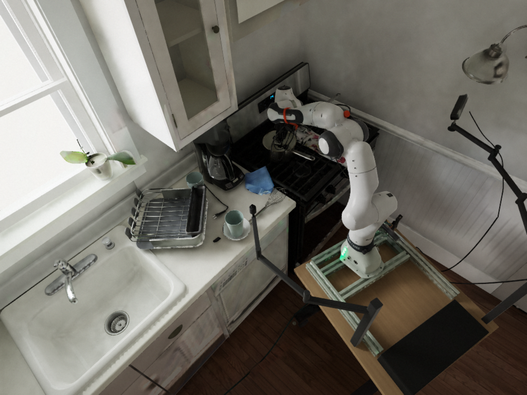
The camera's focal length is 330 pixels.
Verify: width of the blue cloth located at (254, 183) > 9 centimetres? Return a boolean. true
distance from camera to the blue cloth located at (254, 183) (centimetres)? 186
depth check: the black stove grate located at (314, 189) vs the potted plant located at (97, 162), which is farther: black stove grate
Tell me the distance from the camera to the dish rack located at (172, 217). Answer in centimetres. 170
